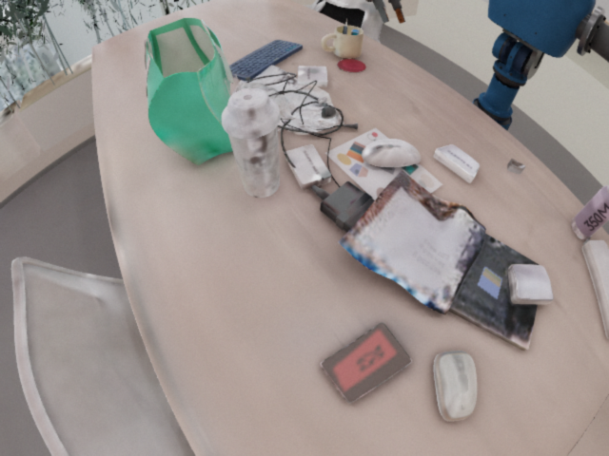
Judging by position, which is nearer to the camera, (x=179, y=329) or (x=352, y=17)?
(x=179, y=329)

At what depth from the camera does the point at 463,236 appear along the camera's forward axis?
1.759 ft

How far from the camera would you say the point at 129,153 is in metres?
0.681

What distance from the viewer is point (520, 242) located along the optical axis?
1.789ft

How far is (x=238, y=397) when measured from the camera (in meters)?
0.411

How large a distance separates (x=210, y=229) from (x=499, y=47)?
97.5 centimetres

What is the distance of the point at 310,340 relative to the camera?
18.07 inches

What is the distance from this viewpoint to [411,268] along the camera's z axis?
1.604 feet

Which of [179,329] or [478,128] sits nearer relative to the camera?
[179,329]

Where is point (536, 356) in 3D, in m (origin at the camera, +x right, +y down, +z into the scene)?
(0.413, 0.230, 0.422)

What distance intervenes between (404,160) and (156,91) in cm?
49.2

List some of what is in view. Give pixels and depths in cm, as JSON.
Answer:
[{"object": "green tote bag", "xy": [193, 107], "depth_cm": 50.5}, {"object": "blue keyboard", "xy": [247, 64], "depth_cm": 86.0}, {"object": "food pouch", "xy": [429, 271], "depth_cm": 48.9}, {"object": "whitish shaker bottle", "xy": [266, 176], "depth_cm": 54.9}, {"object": "small white box", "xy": [311, 176], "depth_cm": 60.4}]

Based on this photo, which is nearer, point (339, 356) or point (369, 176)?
point (339, 356)

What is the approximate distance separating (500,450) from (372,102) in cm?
81.9

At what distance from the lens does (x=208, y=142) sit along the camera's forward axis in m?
0.613

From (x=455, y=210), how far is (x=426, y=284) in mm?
184

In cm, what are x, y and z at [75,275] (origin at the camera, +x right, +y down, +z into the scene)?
(-44.9, 9.4, 50.0)

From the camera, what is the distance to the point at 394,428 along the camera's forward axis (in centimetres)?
38.3
